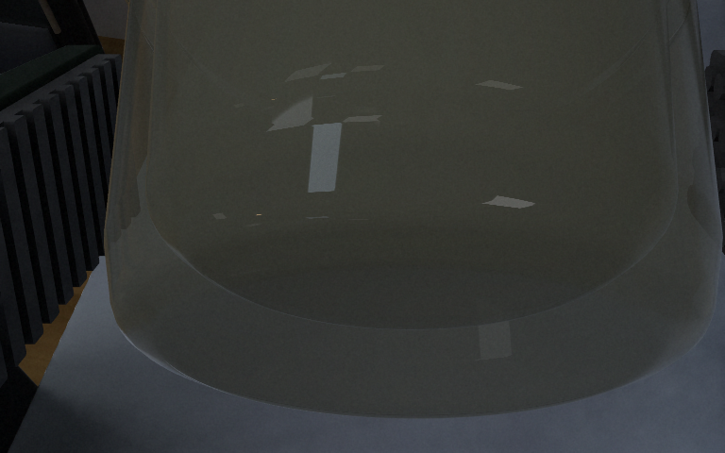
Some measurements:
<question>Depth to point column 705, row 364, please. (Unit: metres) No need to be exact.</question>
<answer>0.25</answer>
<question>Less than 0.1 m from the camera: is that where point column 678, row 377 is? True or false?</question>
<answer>False.</answer>
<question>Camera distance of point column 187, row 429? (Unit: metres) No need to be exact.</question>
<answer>0.24</answer>
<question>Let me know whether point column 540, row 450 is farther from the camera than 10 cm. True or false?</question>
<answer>True.</answer>
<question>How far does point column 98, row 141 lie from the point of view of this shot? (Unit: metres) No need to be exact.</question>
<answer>0.10</answer>
